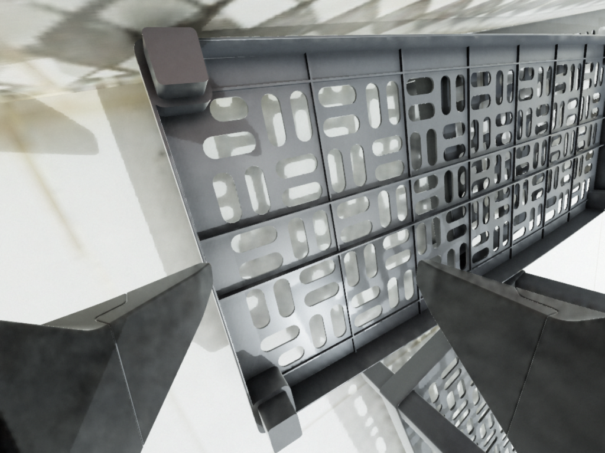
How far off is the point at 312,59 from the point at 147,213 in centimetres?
14.0

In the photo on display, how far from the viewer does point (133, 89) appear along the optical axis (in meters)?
0.15

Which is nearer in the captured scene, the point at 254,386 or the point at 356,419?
the point at 254,386

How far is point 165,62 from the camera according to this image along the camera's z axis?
3.72 inches

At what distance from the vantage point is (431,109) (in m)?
0.22

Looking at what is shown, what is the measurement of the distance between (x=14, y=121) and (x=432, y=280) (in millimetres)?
213

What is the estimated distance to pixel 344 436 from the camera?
0.29 m

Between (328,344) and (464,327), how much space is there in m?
0.14

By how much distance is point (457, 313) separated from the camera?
0.08 meters

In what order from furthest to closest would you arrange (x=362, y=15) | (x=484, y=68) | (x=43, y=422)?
(x=484, y=68), (x=362, y=15), (x=43, y=422)

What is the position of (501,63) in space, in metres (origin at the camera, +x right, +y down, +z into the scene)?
(0.179, -0.147, 0.234)

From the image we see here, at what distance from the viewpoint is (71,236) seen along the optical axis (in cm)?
15.2

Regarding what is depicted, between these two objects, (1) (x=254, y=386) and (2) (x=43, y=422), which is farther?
(1) (x=254, y=386)

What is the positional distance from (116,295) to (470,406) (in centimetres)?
38.0

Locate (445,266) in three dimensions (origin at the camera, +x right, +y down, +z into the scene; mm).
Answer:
(53, 15, 97)

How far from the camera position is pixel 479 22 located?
9.86 inches

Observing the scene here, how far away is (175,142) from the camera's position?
0.13 metres
